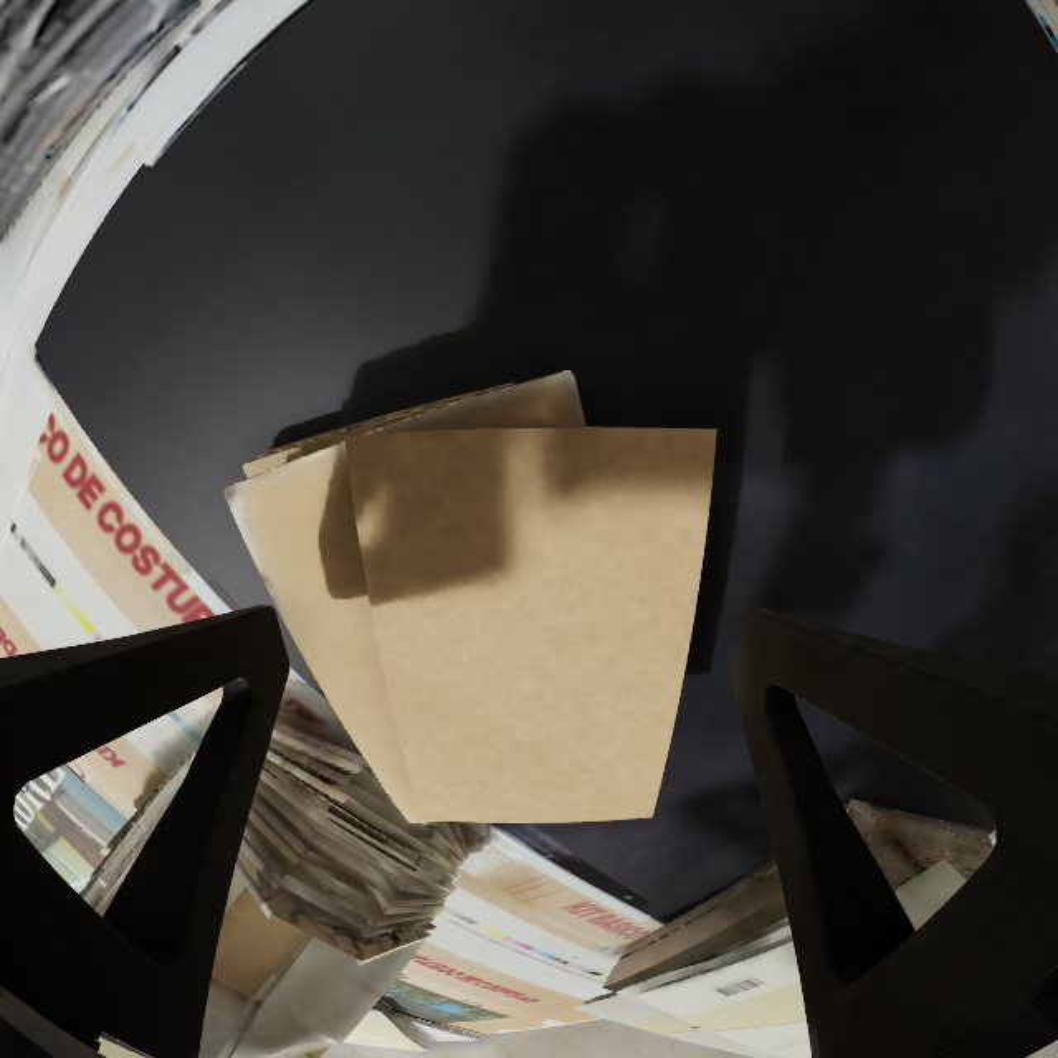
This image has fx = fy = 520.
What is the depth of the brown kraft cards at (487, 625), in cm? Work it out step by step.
Physical size ≈ 6.3 cm
Endpoints: (375, 627), (692, 623)
Size in the image = √((692 − 375)² + (627 − 623)²) = 317 px
Distance from the camera = focal length × physical size ÷ size in the image = 520 × 6.3 ÷ 317 = 10.3 cm
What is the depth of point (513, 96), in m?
0.091
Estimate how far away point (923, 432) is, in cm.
12.1
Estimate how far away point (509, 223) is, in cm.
10.4
